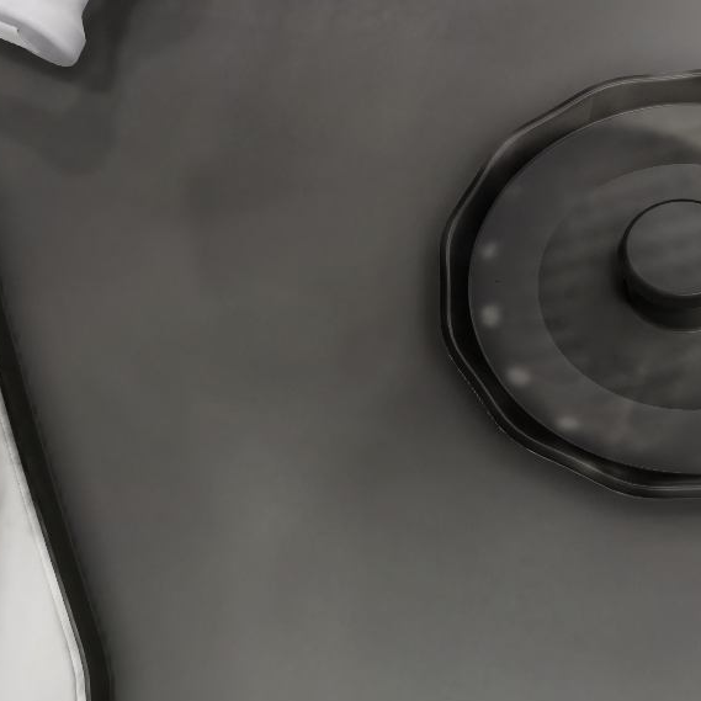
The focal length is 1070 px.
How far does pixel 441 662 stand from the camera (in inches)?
7.20

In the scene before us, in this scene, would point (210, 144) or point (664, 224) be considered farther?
point (210, 144)

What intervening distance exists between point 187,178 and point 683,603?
0.429 ft

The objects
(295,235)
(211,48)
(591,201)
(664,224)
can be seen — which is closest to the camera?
(664,224)

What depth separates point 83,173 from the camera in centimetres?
23.7

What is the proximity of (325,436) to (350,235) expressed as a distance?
0.135 feet

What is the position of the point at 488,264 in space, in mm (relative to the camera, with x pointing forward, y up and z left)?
(195, 16, -25)

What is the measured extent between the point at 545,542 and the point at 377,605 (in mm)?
32

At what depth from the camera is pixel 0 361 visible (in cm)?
21.5

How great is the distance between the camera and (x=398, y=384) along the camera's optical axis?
201 millimetres

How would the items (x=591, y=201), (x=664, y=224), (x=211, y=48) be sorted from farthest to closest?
(x=211, y=48) > (x=591, y=201) > (x=664, y=224)

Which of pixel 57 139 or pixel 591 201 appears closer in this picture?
pixel 591 201

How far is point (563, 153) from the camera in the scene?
199 millimetres

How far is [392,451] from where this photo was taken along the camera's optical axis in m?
0.197

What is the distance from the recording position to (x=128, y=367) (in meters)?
0.218

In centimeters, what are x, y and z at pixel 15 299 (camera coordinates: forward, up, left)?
(23.1, 1.1, 7.1)

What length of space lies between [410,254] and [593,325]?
1.58 inches

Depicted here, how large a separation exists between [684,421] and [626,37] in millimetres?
80

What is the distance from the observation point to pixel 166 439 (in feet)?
0.692

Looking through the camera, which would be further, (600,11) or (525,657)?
(600,11)

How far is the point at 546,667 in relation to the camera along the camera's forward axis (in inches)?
6.99

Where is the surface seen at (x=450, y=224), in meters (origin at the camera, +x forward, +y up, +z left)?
(0.194, 0.023, -0.018)

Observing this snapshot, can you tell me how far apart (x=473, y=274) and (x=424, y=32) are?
0.059m
